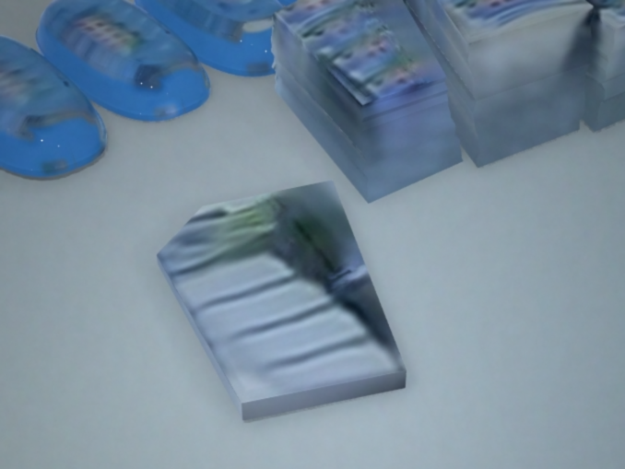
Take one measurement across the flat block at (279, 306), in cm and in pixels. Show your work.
True size ≈ 7.4 cm
Opposite edges: (198, 338), (368, 272)
Size in the image = √((368 − 198)² + (338 − 272)²) = 182 px
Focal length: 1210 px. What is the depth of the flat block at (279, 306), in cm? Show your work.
Distance = focal length × true size ÷ size in the image = 1210 × 7.4 ÷ 182 = 49.2 cm
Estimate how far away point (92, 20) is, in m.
0.59
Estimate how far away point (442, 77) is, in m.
0.53
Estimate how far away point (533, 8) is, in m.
0.53
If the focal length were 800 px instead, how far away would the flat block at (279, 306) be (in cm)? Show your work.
Distance = focal length × true size ÷ size in the image = 800 × 7.4 ÷ 182 = 32.5 cm
